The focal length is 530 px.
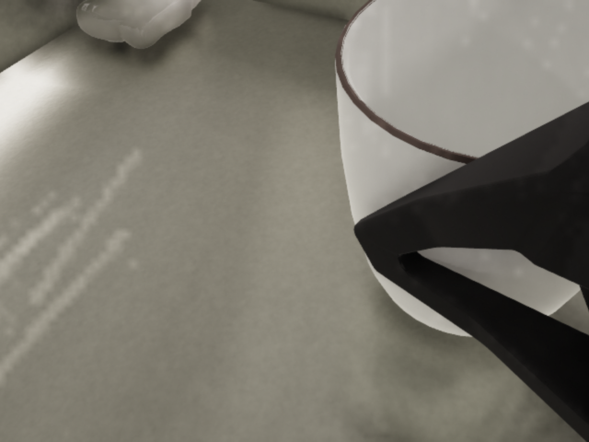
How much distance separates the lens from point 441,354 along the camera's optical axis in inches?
6.61

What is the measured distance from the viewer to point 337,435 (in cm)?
15.4

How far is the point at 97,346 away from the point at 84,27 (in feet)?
0.740

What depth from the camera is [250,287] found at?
19.3 centimetres

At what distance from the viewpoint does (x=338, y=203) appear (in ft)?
0.710

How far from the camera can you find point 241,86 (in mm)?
281

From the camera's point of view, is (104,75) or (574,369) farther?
(104,75)

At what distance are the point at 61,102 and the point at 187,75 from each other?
0.070m

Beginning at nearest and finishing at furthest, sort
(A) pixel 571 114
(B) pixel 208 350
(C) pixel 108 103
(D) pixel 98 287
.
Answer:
(A) pixel 571 114
(B) pixel 208 350
(D) pixel 98 287
(C) pixel 108 103

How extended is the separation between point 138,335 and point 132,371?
13mm

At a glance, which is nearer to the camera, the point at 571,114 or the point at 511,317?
the point at 571,114

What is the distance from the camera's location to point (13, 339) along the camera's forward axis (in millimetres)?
188

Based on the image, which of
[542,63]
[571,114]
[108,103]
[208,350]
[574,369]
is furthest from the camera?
[108,103]

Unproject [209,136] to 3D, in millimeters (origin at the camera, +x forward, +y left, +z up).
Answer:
(254, 41, 40)

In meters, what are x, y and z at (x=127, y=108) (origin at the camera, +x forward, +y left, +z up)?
(0.278, 0.088, 0.059)

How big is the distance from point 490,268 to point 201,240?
12.4cm

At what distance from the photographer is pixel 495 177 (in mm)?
71

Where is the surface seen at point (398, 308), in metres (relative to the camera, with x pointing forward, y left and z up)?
(0.181, -0.036, -0.030)

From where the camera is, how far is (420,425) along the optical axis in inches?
6.06

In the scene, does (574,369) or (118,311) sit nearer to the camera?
(574,369)

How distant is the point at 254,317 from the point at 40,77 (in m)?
0.216

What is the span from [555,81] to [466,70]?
0.083 ft

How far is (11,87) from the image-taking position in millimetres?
303
